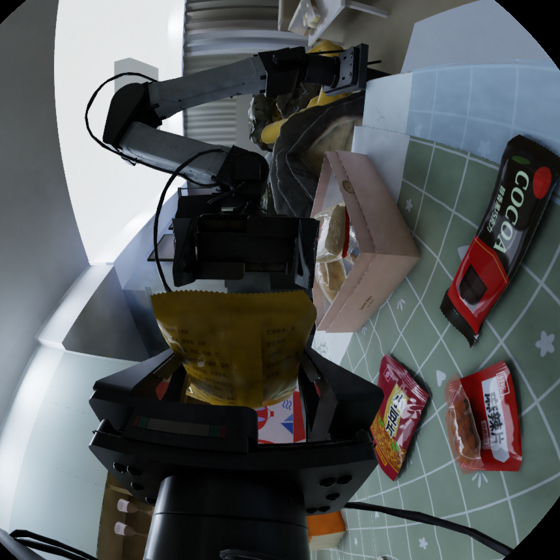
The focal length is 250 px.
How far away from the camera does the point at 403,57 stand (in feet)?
3.542

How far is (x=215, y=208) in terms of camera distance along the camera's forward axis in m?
0.326

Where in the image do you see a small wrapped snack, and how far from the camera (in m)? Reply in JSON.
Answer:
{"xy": [458, 432], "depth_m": 0.121}

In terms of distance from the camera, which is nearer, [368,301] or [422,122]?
[422,122]

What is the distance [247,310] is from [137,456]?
83 millimetres

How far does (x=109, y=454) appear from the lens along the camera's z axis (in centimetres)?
5.8

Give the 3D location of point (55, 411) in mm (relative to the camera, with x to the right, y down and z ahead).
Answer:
(-1414, 848, 992)

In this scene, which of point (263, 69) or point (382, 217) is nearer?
point (382, 217)

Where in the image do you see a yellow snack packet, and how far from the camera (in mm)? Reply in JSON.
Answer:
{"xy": [237, 356], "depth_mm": 121}

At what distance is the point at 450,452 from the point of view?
0.470 ft

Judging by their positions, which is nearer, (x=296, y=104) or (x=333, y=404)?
(x=333, y=404)

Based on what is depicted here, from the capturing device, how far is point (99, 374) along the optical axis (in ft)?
4.222

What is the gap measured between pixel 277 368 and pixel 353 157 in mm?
313

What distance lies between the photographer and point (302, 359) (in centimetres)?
13.9

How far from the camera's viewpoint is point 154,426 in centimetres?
6.8

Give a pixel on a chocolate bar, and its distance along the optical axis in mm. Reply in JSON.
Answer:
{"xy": [511, 211], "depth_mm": 103}

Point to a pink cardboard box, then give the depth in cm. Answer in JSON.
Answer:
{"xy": [389, 238], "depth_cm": 23.6}

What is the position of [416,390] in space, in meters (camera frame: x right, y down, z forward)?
(0.134, 0.105, 0.205)

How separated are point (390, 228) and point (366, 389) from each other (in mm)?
197

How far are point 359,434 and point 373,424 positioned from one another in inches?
10.09

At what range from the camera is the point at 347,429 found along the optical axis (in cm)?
9.5
